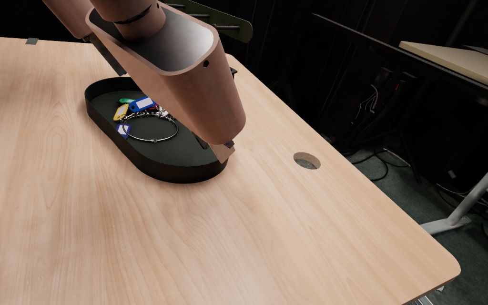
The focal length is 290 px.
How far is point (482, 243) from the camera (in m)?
1.45
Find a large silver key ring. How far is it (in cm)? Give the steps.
Pixel: (120, 111)
Endpoints: (114, 114), (175, 122)
Apparent span = sqrt((175 - 114)^2 + (122 - 114)^2) = 62 px
True span ≈ 10.0 cm
Depth = focal length * true span / apparent span = 290 * 10.0 / 62 = 46.8 cm
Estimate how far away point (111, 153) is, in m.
0.42
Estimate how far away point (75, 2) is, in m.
0.40
